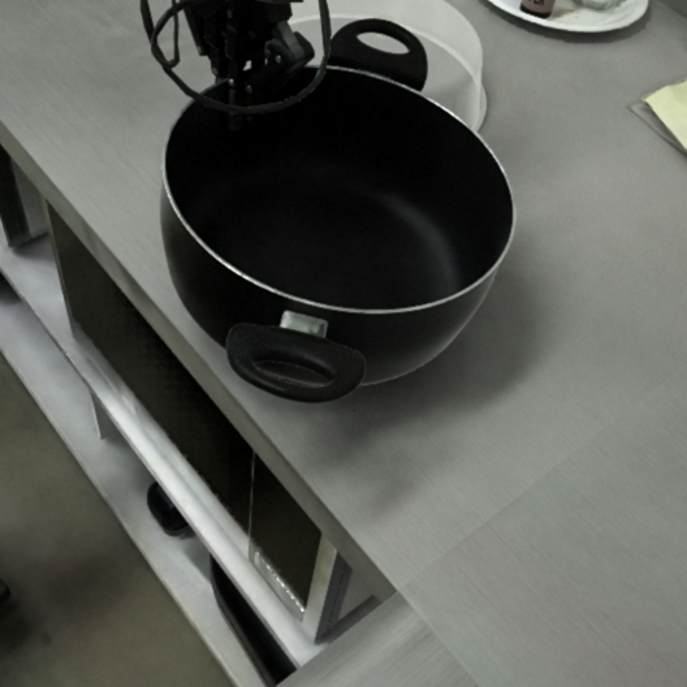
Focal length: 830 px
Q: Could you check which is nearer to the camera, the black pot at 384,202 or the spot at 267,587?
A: black pot at 384,202
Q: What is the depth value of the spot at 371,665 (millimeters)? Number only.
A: 494
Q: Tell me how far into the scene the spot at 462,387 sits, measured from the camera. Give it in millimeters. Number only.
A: 630
